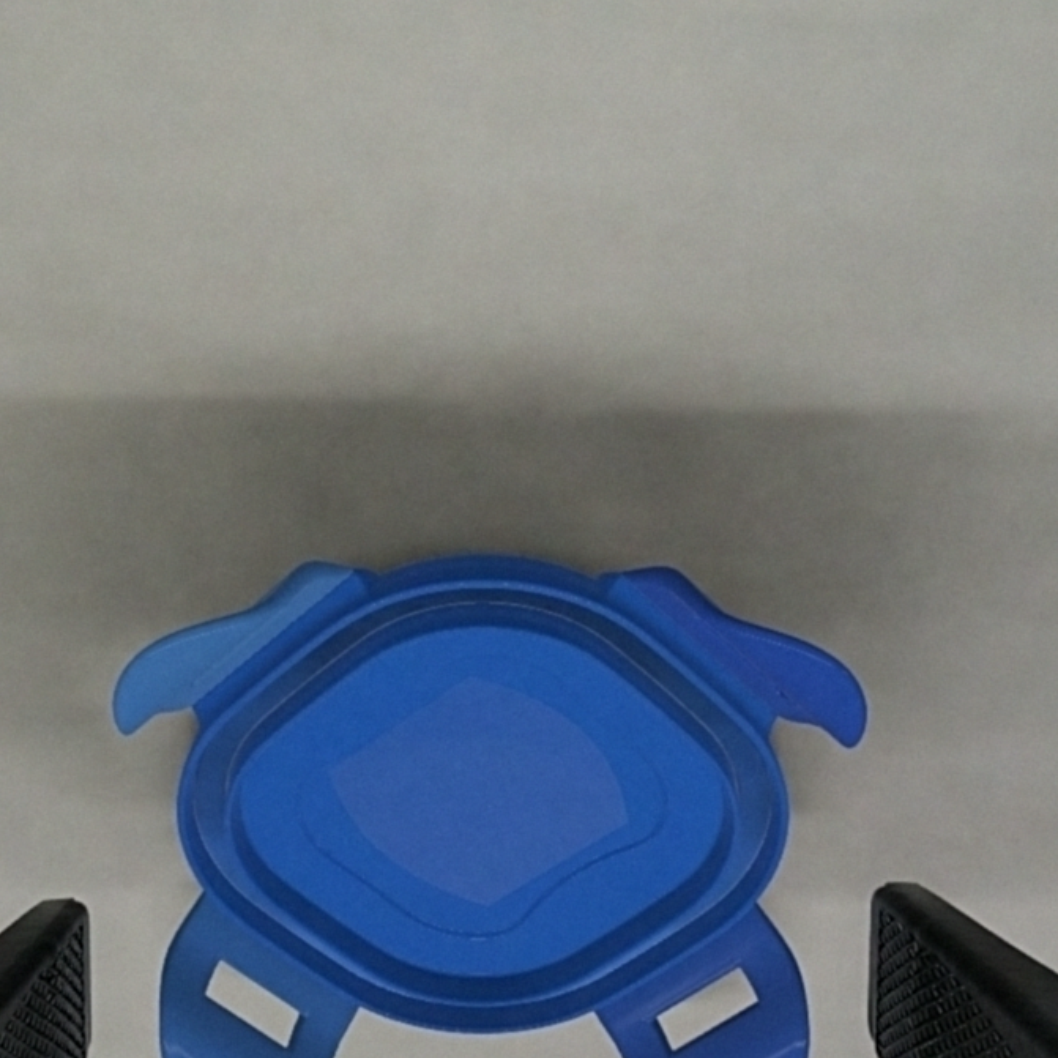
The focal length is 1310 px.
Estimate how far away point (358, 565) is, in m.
0.18
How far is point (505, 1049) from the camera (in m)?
0.22
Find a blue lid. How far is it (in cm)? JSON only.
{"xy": [533, 871], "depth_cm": 19.8}
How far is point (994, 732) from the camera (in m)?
0.19
